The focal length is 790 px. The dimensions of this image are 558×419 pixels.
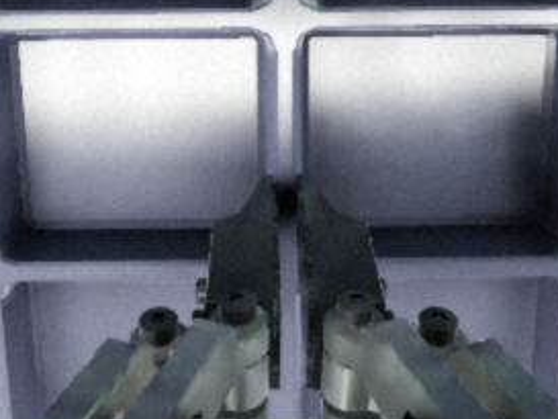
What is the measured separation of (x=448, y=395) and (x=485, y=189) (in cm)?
10.7

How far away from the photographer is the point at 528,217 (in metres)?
0.209

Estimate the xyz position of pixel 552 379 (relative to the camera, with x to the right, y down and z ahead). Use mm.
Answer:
(70, 43, 212)

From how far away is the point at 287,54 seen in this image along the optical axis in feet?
0.574

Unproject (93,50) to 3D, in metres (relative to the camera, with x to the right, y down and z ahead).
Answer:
(-0.046, -0.040, 0.191)

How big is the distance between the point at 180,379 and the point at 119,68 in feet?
0.341

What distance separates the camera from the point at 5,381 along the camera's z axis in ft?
0.662

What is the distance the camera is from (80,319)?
216mm

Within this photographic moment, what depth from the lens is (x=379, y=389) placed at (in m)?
0.123

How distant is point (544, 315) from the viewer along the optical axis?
0.213m

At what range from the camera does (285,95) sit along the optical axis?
0.178 m

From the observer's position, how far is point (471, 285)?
216 mm

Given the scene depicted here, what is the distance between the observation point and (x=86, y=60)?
192 mm

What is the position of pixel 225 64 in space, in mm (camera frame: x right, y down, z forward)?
(-13, -36, 193)
